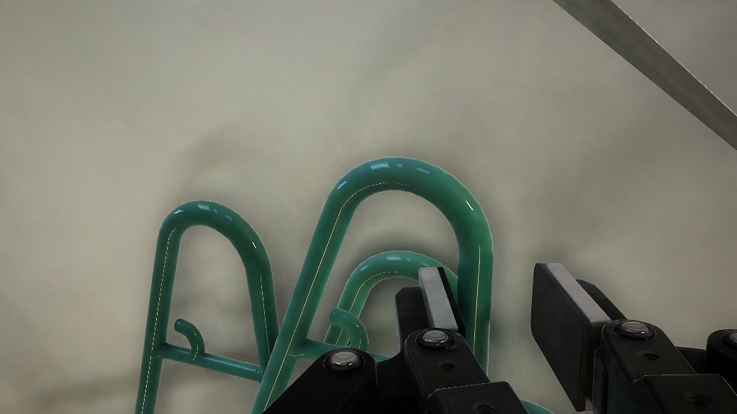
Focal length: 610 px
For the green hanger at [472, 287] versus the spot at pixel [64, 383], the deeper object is the spot at pixel [64, 383].
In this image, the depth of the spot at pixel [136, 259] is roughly 25.1 cm.
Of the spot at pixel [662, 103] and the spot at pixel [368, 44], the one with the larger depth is the spot at pixel [368, 44].
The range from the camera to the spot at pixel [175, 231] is 20.6 cm.
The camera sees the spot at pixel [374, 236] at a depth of 20.0 cm.
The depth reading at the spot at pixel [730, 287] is 16.0 cm.
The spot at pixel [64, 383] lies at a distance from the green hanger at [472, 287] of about 23.7 cm.
